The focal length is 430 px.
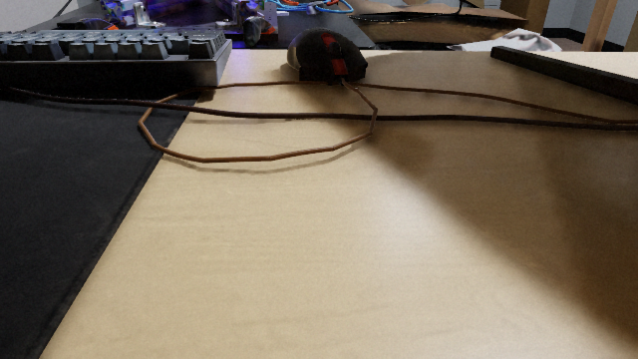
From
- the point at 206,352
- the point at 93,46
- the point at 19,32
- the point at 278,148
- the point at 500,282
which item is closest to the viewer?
the point at 206,352

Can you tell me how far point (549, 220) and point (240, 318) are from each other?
161mm

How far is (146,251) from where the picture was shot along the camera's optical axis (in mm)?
193

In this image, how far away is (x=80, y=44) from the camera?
0.351m

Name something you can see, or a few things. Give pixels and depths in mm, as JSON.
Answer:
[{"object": "brown cable", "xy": [626, 121], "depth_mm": 331}, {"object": "keyboard cable", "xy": [152, 105], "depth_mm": 326}]

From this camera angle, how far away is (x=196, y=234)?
0.204 metres

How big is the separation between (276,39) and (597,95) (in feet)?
1.589

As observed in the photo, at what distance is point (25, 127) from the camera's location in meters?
0.303

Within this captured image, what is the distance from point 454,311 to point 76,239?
0.541 feet

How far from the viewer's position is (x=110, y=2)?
0.706m

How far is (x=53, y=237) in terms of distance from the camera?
195 mm

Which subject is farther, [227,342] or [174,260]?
[174,260]

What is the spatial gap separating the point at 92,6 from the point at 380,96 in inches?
36.30

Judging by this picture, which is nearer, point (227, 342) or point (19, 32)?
point (227, 342)

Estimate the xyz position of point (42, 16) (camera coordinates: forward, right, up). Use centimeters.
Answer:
(171.4, -109.9, 64.8)

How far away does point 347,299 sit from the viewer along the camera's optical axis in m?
0.170

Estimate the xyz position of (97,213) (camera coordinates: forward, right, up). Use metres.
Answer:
(0.212, -0.109, -0.017)

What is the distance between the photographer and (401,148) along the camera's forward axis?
0.292 m
